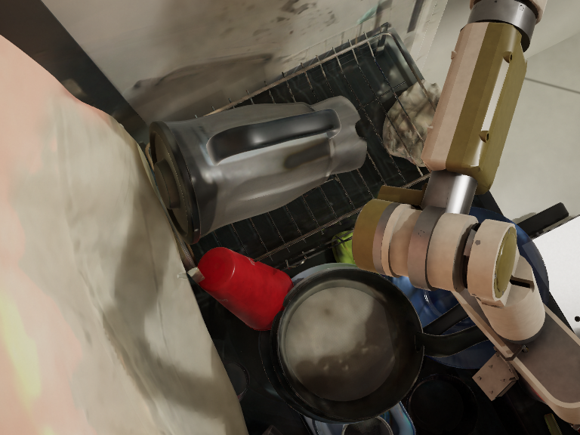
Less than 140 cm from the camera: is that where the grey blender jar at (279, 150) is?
Yes.
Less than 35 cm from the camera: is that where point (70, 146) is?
No.
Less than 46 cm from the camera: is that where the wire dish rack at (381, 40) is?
No.
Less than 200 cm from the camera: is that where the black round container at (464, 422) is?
Yes.
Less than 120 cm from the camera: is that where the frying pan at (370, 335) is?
Yes.
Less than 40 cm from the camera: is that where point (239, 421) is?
No.
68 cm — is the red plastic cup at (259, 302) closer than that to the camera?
No.
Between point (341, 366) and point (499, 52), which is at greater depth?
Point (341, 366).
